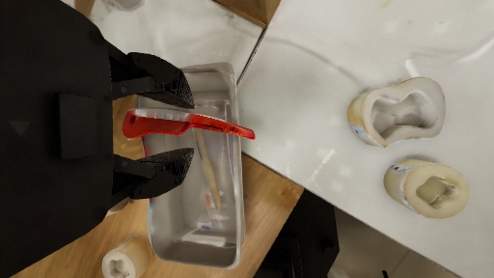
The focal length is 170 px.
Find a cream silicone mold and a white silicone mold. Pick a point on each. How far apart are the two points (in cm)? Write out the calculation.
Cream silicone mold: at (424, 190), depth ≈ 19.9 cm
White silicone mold: at (386, 114), depth ≈ 20.6 cm
Gap across the image ≈ 10.1 cm
Depth gap = 20.6 − 19.9 = 0.7 cm
Total distance = √(gap across the image² + depth gap²) = √(10.1² + 0.7²) = 10.1 cm
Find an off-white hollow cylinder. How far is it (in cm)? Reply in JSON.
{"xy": [129, 265], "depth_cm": 26.8}
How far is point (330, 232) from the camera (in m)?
0.693
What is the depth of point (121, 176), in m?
0.100
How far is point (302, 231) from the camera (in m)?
0.715
